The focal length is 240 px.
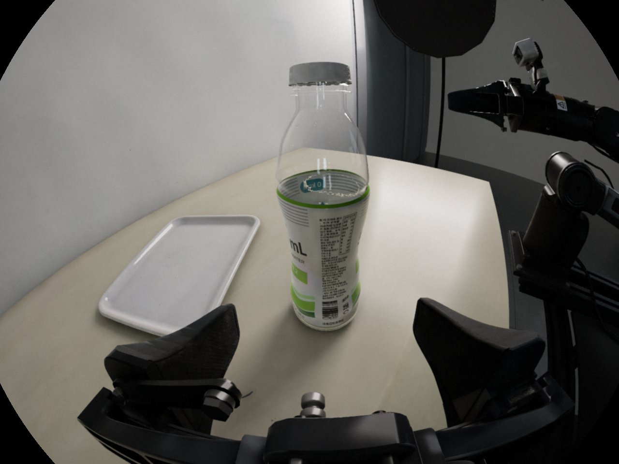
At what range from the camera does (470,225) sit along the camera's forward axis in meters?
0.37

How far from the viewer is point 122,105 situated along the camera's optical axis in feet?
1.13

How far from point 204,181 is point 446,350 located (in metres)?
0.65

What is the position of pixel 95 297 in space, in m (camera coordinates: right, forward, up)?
(-0.334, 0.253, -0.101)

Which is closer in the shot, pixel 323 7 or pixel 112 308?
pixel 112 308

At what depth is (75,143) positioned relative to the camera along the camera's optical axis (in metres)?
0.29

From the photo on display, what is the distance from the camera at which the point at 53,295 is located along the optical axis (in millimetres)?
242

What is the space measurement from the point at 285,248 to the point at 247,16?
70.5 centimetres

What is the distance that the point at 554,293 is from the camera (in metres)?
0.20

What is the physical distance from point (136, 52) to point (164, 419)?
622 millimetres

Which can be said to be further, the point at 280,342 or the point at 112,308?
the point at 112,308

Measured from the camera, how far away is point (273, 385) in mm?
175

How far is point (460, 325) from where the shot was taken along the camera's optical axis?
0.247 feet

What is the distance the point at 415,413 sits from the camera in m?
0.14

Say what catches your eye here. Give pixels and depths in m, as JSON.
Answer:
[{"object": "clear bottle", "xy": [316, 175], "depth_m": 0.137}, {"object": "white tray", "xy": [201, 251], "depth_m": 0.343}, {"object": "bottle cap", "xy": [318, 74], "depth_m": 0.115}]

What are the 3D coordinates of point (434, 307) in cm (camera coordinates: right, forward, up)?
(5.8, 9.7, -3.6)

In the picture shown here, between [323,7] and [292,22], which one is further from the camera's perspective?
[323,7]

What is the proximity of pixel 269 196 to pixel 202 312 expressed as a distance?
321 millimetres
